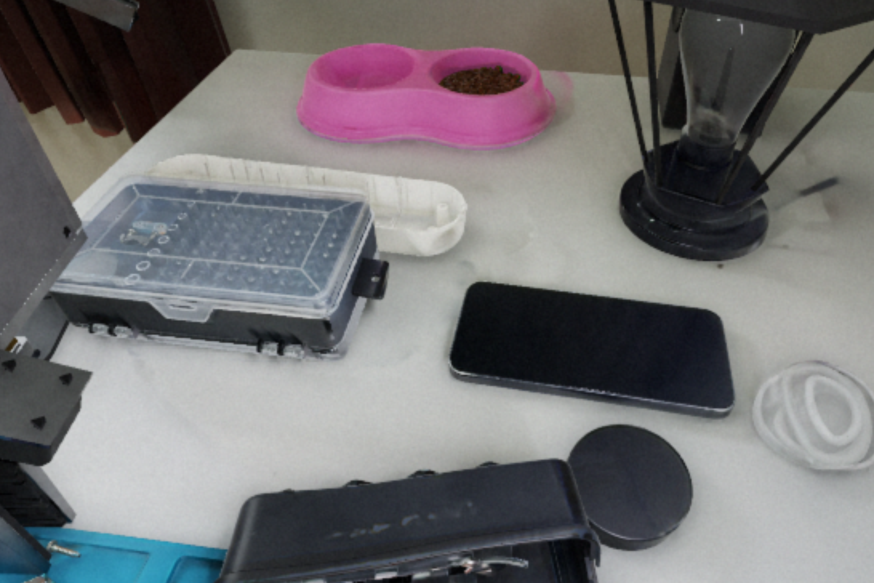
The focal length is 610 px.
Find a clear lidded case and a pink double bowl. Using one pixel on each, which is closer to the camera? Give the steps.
Clear lidded case: at (181, 273), depth ~ 30.7 cm
Pink double bowl: at (372, 82), depth ~ 57.4 cm
Depths: 30.7 < 57.4
Closer: clear lidded case
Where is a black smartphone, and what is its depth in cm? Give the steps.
Position in the image: (596, 351)
Edge pixels: (456, 326), (729, 366)
Size in the image = sqrt((729 - 456)**2 + (366 - 326)**2) = 276 px
True size ~ 14.7 cm
Depth = focal length * true size / size in the image = 610 * 14.7 / 276 = 32.5 cm
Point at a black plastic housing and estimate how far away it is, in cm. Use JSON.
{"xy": [349, 537], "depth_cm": 20.9}
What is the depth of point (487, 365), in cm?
32.3
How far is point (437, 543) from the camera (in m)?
0.204
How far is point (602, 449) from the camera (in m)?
0.284
